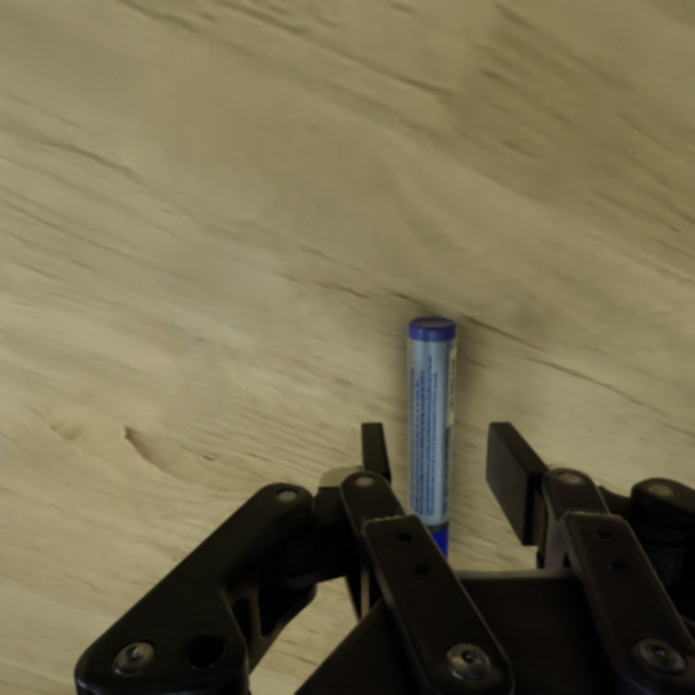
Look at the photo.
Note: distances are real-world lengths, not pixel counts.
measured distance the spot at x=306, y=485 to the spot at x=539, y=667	16 centimetres
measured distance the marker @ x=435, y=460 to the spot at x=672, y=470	11 centimetres
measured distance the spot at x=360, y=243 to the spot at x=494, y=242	5 centimetres
